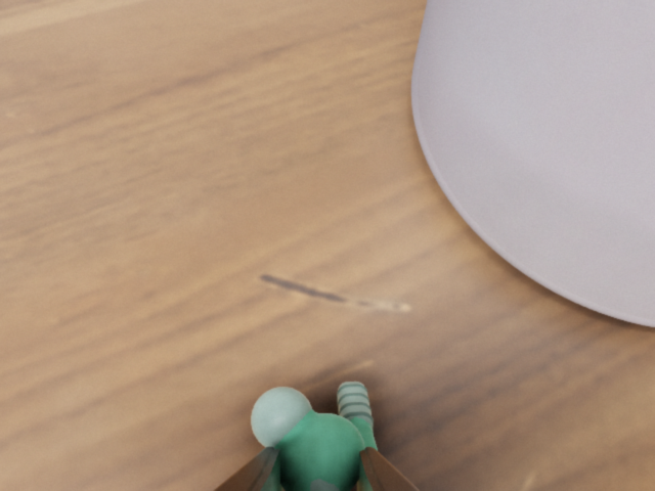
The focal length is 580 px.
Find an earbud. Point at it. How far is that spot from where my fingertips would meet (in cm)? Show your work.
Where the fingertips would meet: pixel (315, 465), depth ≈ 10.6 cm
Earbud: pixel (326, 453), depth ≈ 9.8 cm
Forward = object depth − fingertip depth = 9.8 − 10.6 = -0.8 cm
Right of the fingertips ≈ 0.2 cm
Down from the fingertips ≈ -0.5 cm
Straight-line distance = √(forward² + right² + down²) = √((-0.8)² + 0.2² + (-0.5)²) = 1.0 cm
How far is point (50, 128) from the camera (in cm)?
15.9
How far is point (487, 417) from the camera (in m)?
0.13
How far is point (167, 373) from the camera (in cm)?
13.2
